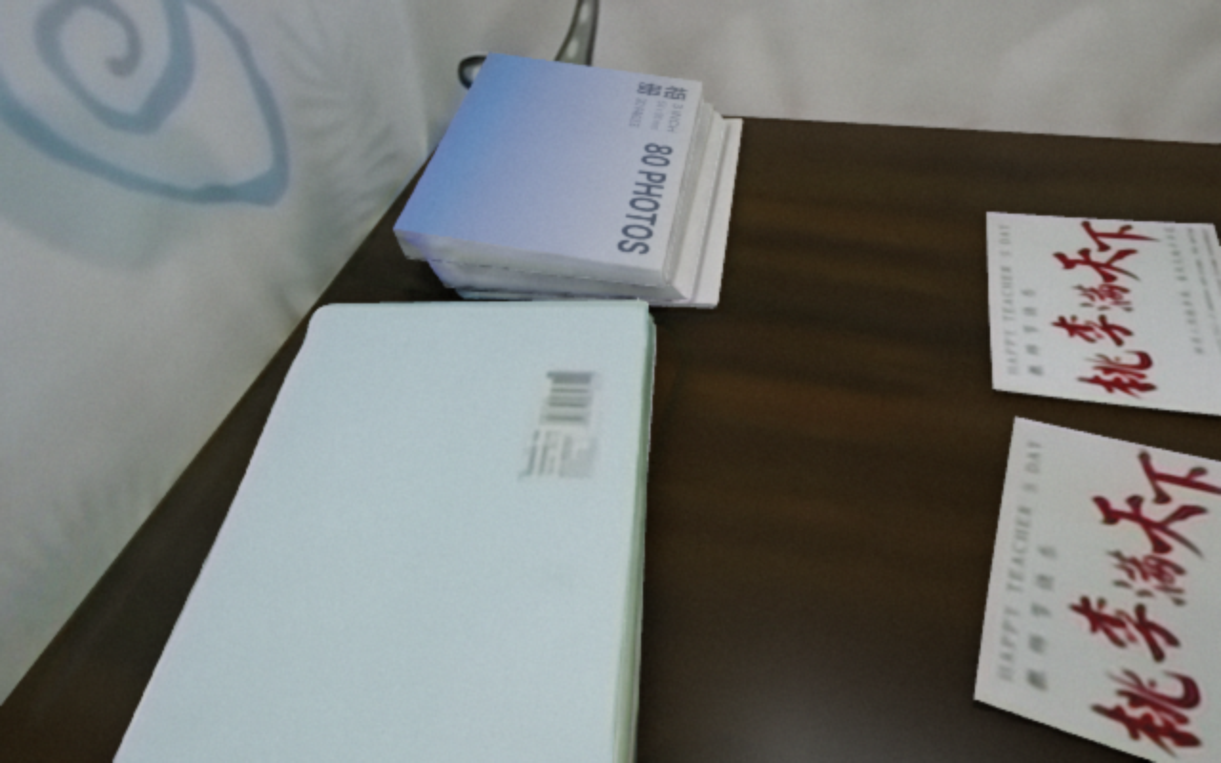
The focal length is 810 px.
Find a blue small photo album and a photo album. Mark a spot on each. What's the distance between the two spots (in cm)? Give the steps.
Blue small photo album: at (556, 187), depth ~ 38.0 cm
Photo album: at (706, 172), depth ~ 41.4 cm
Difference in the image plane ~ 7.6 cm
Depth difference = 41.4 - 38.0 = 3.4 cm
Distance = sqrt(difference in the image plane**2 + depth difference**2) = sqrt(7.6**2 + 3.4**2) = 8.3 cm
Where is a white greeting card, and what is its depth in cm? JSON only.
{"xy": [1120, 283], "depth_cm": 33.7}
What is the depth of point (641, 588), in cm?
26.6
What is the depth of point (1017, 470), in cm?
28.3
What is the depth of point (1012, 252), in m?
0.357
